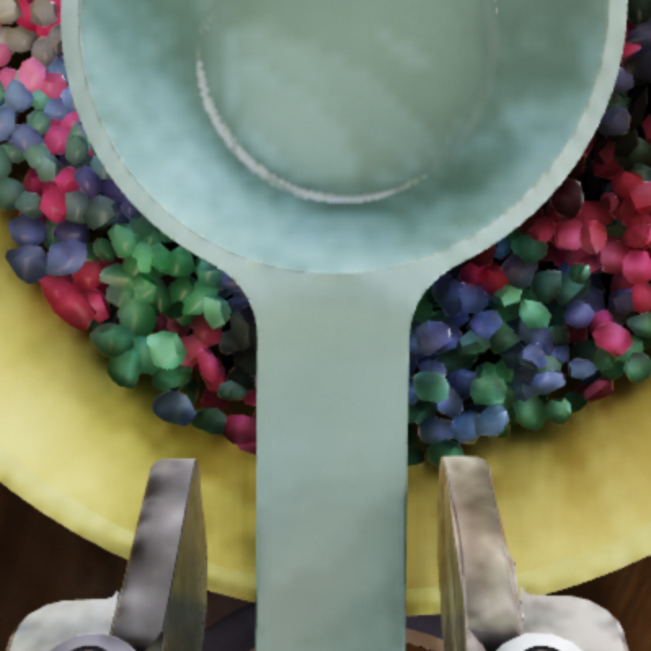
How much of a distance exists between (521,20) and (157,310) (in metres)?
0.079

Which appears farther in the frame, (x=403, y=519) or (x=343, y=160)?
(x=343, y=160)

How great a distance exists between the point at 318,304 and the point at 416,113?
0.161 ft

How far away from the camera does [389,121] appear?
0.660ft

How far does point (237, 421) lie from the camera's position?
0.669ft

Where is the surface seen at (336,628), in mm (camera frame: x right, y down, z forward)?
(2, 46, 175)

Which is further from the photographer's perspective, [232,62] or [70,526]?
[232,62]

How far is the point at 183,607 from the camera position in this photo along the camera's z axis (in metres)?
0.147

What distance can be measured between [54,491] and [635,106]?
0.362 feet

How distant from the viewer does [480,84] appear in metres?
0.200

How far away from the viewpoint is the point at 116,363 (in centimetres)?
20.1

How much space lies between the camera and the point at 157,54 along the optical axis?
0.195 metres

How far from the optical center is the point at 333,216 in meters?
0.199

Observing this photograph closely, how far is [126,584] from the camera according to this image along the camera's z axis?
0.139 metres

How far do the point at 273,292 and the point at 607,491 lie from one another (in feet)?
0.207

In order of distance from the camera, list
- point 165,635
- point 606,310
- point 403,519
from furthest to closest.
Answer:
point 606,310 > point 403,519 > point 165,635

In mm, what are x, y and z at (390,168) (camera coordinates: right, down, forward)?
(11, -27, 201)
